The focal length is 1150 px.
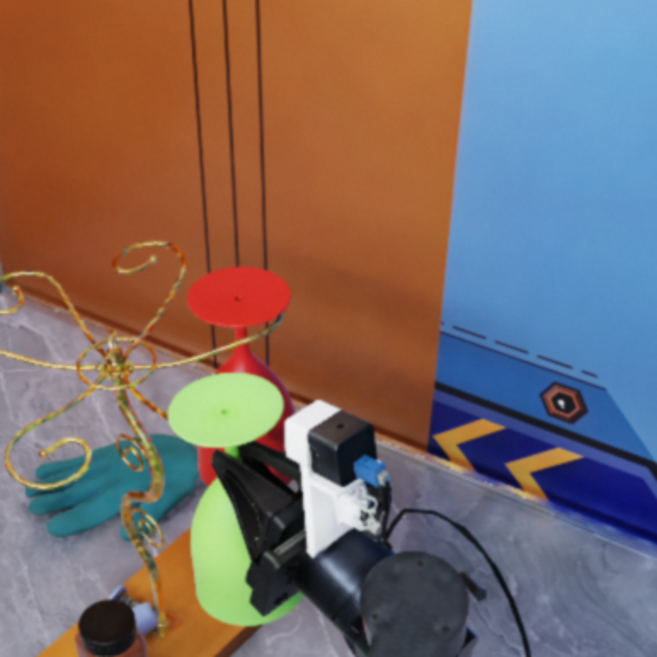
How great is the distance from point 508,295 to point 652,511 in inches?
10.37

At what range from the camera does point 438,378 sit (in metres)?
1.17

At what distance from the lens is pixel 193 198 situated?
1212mm

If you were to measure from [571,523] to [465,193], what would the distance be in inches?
13.78

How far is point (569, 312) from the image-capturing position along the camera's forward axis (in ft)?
3.43

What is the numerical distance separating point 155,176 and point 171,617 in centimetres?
47.1

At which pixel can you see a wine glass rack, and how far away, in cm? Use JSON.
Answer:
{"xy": [169, 593], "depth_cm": 102.8}

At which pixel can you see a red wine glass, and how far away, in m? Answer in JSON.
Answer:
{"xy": [264, 293], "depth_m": 0.841}

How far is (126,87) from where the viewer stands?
1.18 m

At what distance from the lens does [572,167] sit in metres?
0.96

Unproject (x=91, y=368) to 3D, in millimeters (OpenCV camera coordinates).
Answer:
(-169, 29, 818)

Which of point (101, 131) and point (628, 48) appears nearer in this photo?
point (628, 48)

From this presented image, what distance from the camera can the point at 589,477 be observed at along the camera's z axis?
3.736 ft

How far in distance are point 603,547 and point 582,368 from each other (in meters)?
0.18

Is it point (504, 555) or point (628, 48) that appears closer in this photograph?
point (628, 48)

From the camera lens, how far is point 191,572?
1047mm

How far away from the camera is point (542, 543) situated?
1111 millimetres

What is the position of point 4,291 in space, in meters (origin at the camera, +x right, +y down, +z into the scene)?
(-0.401, -0.045, 1.425)

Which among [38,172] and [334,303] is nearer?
[334,303]
